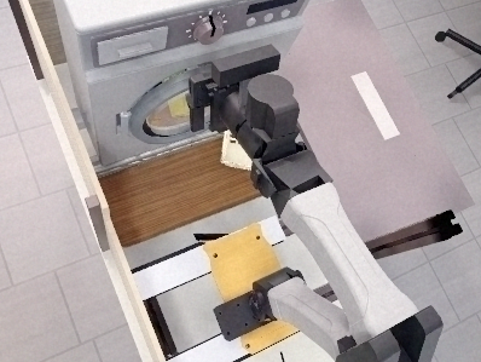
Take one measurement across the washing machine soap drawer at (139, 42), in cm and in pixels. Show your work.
Real span ≈ 9.9 cm
Edge pixels: (97, 53), (166, 36)
Apparent span = √((166 - 97)² + (53 - 36)²) = 71 px
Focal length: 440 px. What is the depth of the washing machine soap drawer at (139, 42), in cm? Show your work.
Depth = focal length · real span / apparent span = 440 · 9.9 / 71 = 61.4 cm
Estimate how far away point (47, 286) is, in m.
1.700
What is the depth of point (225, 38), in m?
0.697
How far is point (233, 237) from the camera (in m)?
0.906
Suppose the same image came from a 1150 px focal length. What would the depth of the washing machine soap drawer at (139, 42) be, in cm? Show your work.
Depth = focal length · real span / apparent span = 1150 · 9.9 / 71 = 160.4 cm
